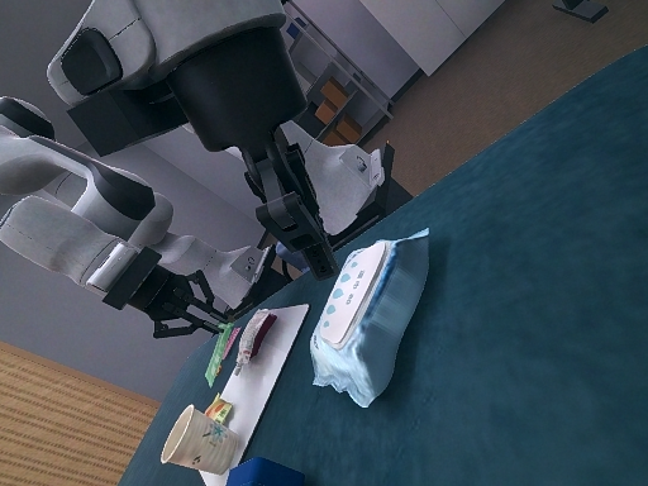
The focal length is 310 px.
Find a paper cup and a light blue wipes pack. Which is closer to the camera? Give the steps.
Paper cup: pixel (206, 436), depth ~ 42.4 cm
Light blue wipes pack: pixel (375, 304), depth ~ 29.4 cm
Comparison: 29.4 < 42.4
Closer: light blue wipes pack
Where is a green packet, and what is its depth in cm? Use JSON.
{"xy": [209, 376], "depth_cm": 52.6}
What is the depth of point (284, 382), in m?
0.46
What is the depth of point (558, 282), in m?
0.22
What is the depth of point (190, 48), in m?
0.15
